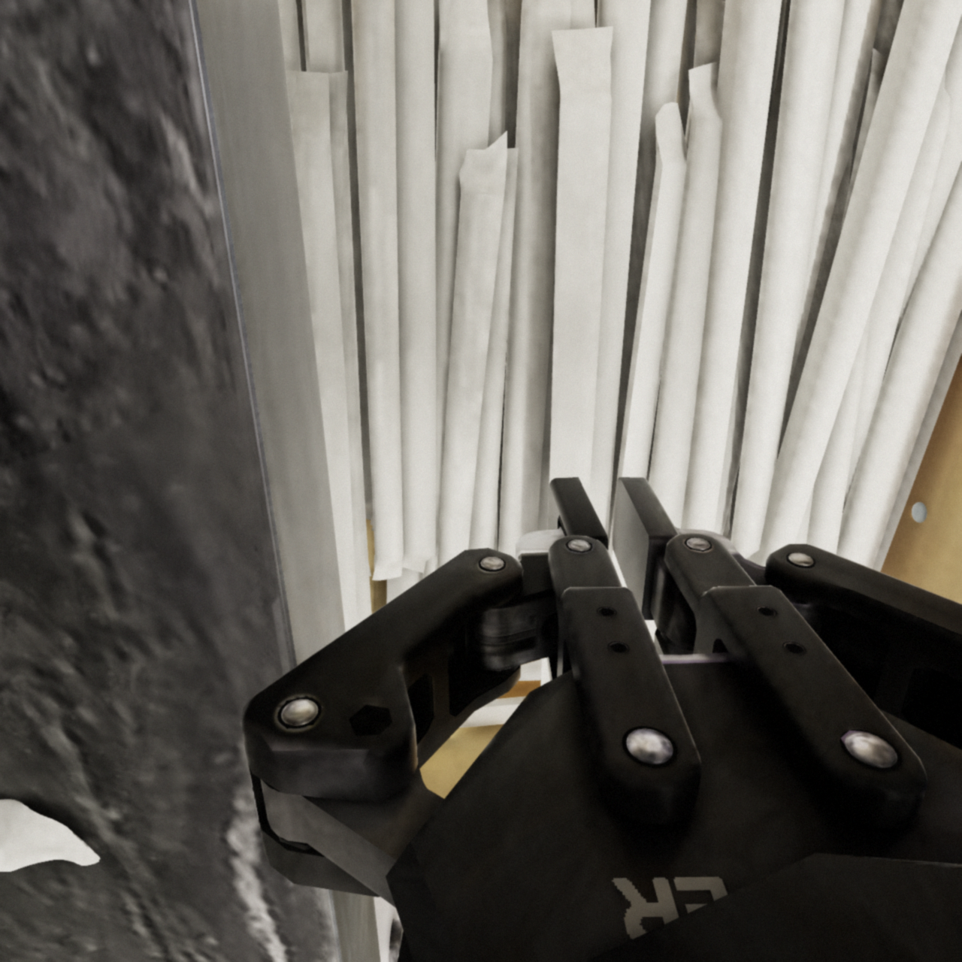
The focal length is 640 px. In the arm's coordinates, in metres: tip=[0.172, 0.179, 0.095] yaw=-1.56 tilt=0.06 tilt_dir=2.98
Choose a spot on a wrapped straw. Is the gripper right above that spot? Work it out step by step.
Wrapped straw: pixel (721, 345)
Spot straight below the gripper: (572, 445)
Error right in the image ~ 0.046 m
Error up in the image ~ 0.033 m
Image right, in the arm's axes = (cos(yaw), sin(yaw)) = (cos(-1.56), sin(-1.56)) = (0.011, -1.000)
Image up, in the arm's axes = (-sin(yaw), cos(yaw)) = (1.000, 0.011)
Move = error right * image right + error up * image up = 0.046 * (0.011, -1.000) + 0.033 * (1.000, 0.011) = (0.034, -0.046) m
New position = tip + move = (0.172, 0.179) + (0.034, -0.046) = (0.206, 0.133) m
Length of the move = sqrt(0.034**2 + (-0.046)**2) = 0.057 m
Lined up (within 0.02 m)? 0.057 >= 0.02, so no
